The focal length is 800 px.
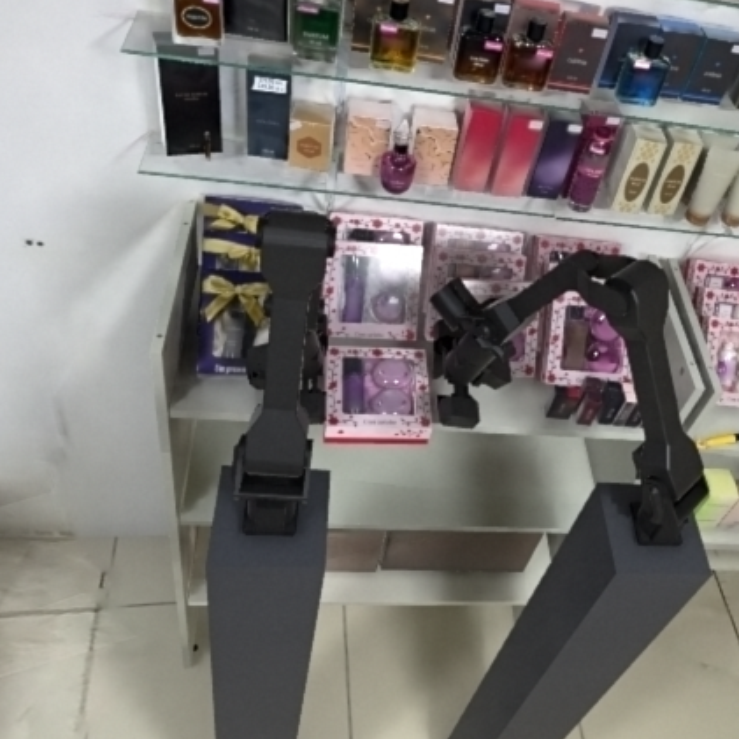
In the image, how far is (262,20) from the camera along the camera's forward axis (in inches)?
45.41

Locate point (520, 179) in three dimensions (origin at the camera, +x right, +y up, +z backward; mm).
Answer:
(253, 320, -1314)

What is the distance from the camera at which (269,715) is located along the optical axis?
1419 mm

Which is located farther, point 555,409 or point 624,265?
point 555,409

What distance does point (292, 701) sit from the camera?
4.501ft

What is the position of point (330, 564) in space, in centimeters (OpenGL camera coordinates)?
(-8.1, -44.1, -189.1)

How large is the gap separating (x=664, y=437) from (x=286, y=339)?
480 mm

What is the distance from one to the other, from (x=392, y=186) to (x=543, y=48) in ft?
1.05

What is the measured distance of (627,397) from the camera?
1343 mm

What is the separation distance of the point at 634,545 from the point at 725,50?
2.492 feet

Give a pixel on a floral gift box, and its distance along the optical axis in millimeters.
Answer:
(388, 395), 1326 millimeters

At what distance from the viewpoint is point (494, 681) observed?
1634 mm

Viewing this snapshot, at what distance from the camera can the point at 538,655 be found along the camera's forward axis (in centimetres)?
136.0

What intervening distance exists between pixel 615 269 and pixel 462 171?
16.45 inches

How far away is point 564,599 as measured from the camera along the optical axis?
124.6 centimetres

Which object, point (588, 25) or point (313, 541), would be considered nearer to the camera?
point (313, 541)

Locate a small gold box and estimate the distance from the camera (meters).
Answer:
[306, 139], 1.280 meters

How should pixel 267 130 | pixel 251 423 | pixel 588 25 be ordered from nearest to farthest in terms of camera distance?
pixel 251 423
pixel 588 25
pixel 267 130

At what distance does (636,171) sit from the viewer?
129.0 cm
